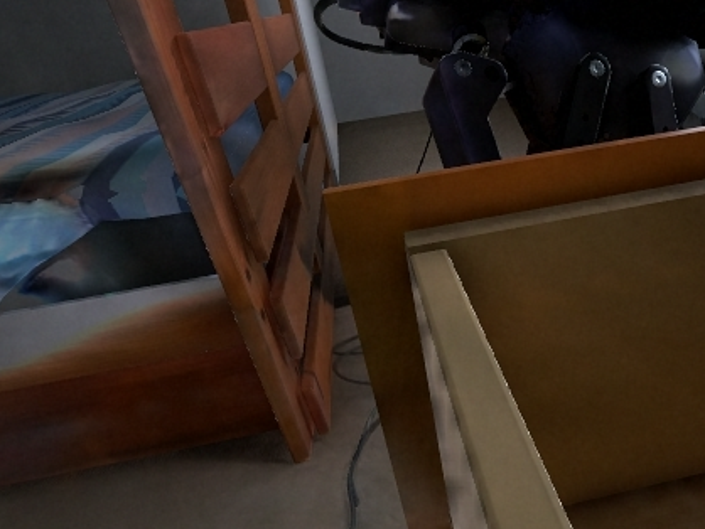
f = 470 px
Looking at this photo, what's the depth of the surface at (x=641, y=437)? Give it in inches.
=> 5.5 inches.
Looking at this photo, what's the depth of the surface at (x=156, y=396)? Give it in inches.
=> 38.5 inches.
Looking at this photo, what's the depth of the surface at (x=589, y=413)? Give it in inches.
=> 5.3 inches.
